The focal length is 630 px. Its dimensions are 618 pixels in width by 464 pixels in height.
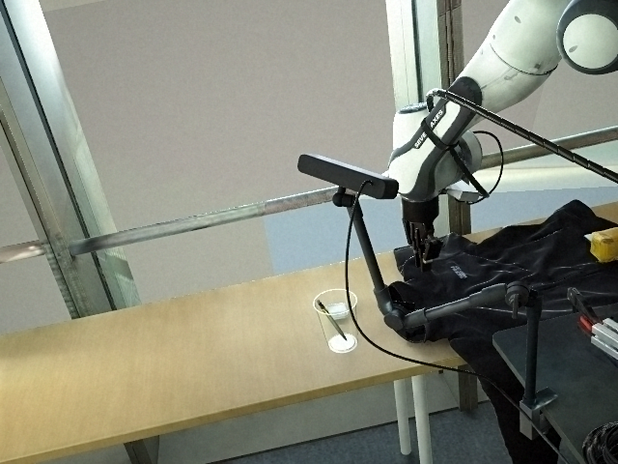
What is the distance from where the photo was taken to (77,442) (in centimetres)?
125.2

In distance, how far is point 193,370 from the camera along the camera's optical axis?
4.555ft

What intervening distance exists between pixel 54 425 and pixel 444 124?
981 mm

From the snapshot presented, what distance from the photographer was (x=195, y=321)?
1550mm

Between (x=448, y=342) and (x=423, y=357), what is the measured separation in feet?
0.23

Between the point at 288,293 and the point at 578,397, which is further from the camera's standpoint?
the point at 288,293

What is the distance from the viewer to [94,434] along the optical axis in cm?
126.3

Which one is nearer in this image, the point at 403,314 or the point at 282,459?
the point at 403,314

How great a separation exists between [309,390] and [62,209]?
831mm

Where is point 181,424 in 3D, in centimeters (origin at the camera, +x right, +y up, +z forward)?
(-25.6, -38.5, 126.5)

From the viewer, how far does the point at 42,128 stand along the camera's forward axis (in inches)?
63.69

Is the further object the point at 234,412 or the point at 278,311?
the point at 278,311

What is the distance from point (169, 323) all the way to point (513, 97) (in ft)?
3.25

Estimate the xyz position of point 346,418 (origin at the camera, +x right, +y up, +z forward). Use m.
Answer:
(0.125, -0.624, 2.123)

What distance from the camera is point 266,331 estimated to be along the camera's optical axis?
147.3 centimetres

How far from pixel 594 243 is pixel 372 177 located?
0.81 meters

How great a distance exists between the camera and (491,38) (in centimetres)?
91.5

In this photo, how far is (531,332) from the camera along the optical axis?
96.9cm

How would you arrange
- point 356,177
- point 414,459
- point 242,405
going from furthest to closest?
point 414,459 → point 242,405 → point 356,177

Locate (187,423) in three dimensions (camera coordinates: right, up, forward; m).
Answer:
(-0.243, -0.384, 1.266)

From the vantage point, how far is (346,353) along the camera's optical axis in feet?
4.47

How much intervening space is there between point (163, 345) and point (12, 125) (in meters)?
0.62

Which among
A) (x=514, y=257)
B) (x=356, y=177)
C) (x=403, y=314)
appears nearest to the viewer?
(x=356, y=177)
